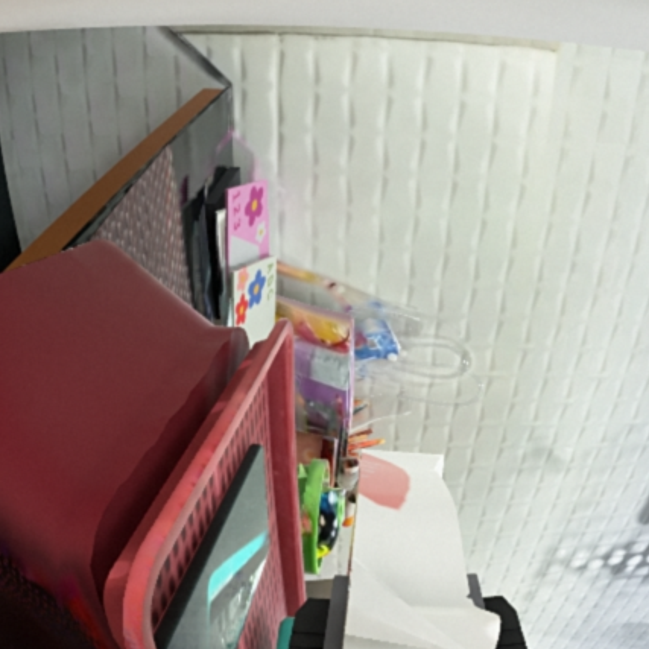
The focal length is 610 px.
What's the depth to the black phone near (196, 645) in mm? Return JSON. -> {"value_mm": 215}
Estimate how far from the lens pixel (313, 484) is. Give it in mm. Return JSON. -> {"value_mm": 601}
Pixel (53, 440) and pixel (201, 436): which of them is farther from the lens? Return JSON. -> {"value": "pixel (201, 436)"}
